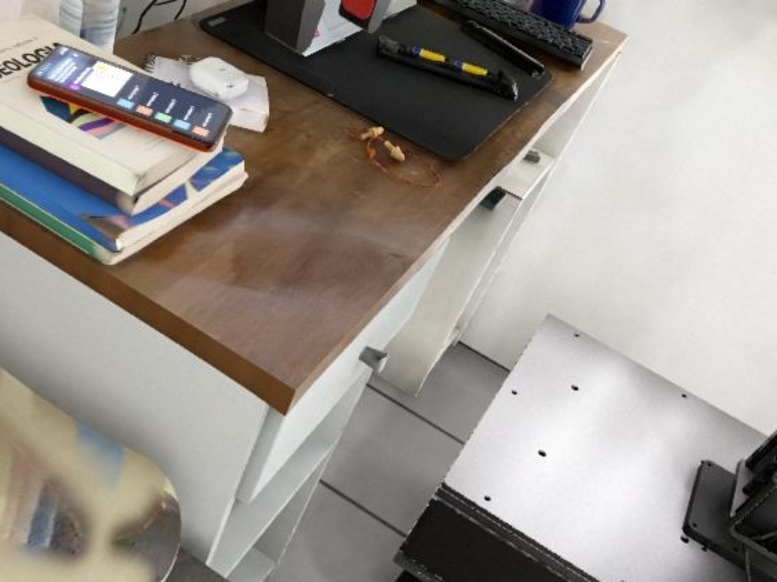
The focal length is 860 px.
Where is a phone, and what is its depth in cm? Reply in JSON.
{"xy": [130, 99], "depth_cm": 74.1}
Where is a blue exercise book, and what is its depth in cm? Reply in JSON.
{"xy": [123, 231], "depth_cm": 69.1}
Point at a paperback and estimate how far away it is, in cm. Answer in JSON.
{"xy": [87, 182], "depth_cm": 71.1}
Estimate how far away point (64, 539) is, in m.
0.620
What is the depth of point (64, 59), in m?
0.757
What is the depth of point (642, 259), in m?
1.739
